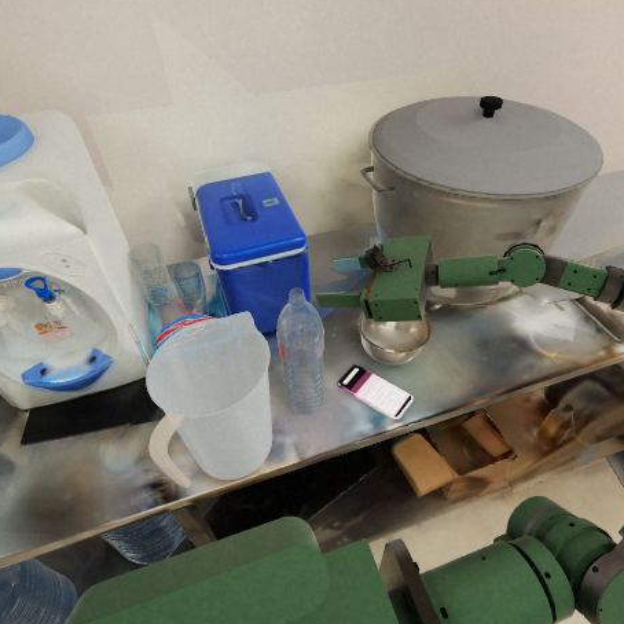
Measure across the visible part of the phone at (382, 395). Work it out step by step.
True size ≈ 16.0 cm
Edge pixels: (345, 373), (405, 409)
Apparent size = √((405 − 345)² + (409 − 373)²) = 70 px
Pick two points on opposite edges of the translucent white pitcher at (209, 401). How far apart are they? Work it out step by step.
True size ≈ 30.0 cm
Edge pixels: (206, 320), (212, 476)
Apparent size = √((212 − 206)² + (476 − 320)²) = 156 px
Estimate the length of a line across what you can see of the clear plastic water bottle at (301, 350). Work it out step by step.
True size ≈ 8.6 cm
Edge pixels: (279, 352), (324, 348)
Apparent size = √((324 − 279)² + (352 − 348)²) = 45 px
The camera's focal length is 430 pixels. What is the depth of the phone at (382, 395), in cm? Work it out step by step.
Distance from the camera = focal length × true size ÷ apparent size = 430 × 16.0 ÷ 70 = 98.3 cm
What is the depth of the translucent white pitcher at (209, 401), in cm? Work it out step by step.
Distance from the camera = focal length × true size ÷ apparent size = 430 × 30.0 ÷ 156 = 82.7 cm
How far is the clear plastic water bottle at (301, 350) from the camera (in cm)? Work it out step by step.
Distance from the camera = focal length × true size ÷ apparent size = 430 × 8.6 ÷ 45 = 82.2 cm
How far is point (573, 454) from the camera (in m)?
1.59
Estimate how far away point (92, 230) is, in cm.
78.4
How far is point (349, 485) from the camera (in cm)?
147.9
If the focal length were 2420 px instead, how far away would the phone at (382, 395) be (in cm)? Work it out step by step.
Distance from the camera = focal length × true size ÷ apparent size = 2420 × 16.0 ÷ 70 = 553.1 cm
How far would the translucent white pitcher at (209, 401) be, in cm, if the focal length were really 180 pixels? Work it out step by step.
Distance from the camera = focal length × true size ÷ apparent size = 180 × 30.0 ÷ 156 = 34.6 cm
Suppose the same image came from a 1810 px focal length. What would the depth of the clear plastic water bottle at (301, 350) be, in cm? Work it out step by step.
Distance from the camera = focal length × true size ÷ apparent size = 1810 × 8.6 ÷ 45 = 345.9 cm
